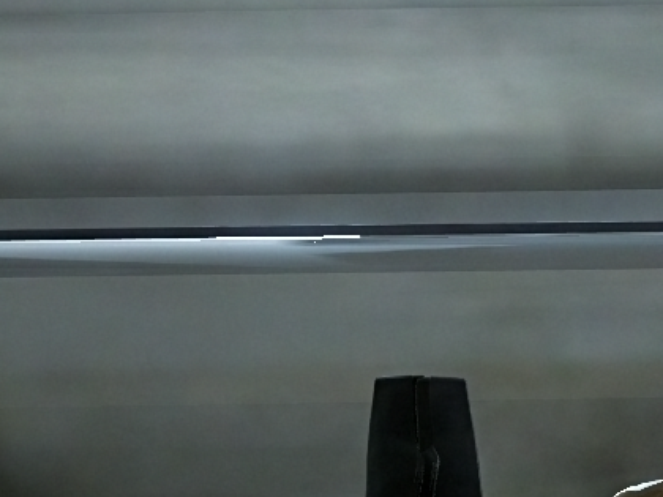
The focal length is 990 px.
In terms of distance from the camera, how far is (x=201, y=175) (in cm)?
16.9

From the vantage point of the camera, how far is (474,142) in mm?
168

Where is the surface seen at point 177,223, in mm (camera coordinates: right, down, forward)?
(-39, -6, 255)

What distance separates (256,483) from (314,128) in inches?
5.82

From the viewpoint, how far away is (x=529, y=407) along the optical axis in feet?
0.90

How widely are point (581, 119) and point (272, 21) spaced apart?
0.204 feet

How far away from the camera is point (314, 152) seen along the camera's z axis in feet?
0.55

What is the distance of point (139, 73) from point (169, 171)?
25 millimetres

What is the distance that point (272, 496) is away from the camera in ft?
0.95

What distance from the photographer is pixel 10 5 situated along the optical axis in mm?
192

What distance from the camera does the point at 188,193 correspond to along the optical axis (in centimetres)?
16.9

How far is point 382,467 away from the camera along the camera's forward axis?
113 millimetres

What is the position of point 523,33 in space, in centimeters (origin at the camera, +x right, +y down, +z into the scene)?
(3.7, -4.1, 18.6)

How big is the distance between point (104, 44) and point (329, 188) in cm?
5.6

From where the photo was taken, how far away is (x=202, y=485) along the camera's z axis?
0.29 metres

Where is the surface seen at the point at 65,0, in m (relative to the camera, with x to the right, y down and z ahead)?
(-0.051, -0.047, 0.191)
